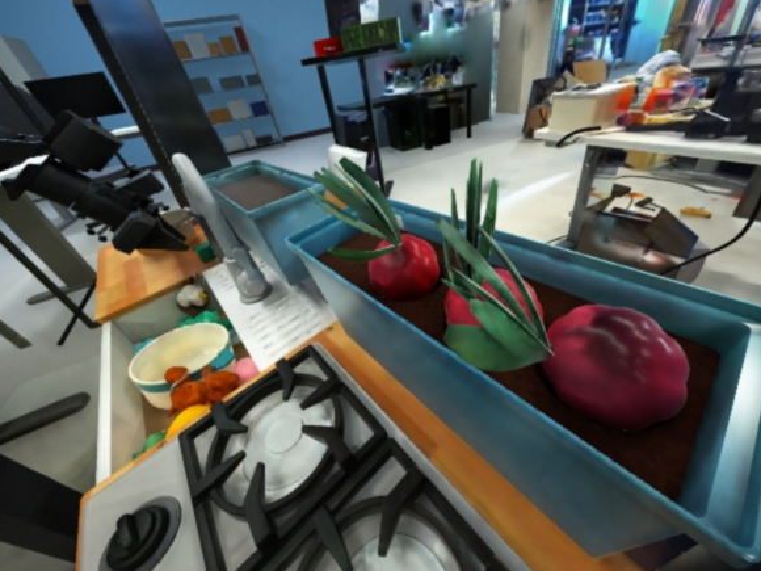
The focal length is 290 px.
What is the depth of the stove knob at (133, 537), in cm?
18.9
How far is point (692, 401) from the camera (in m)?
0.11
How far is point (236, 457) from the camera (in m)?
0.23
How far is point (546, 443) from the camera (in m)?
0.11
